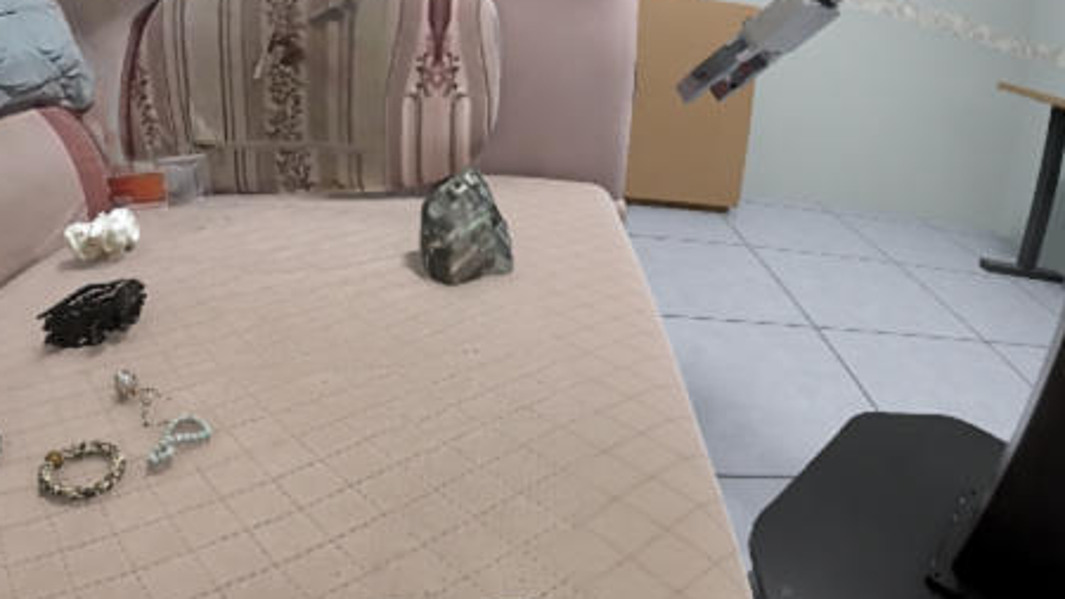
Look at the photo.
1. Check which of the striped cushion at [318, 74] and the white scrunchie at [126, 235] is farther from the camera.
striped cushion
2. the grey hair accessory at [457, 209] how wide
(Unit: centimeters) Roughly is fine. Leave out the unit.
9
3. Please tell me the depth of the grey hair accessory at [457, 209] as seen from the camera. (Unit: centimeters) Roughly is fine. Leave out the unit.
68
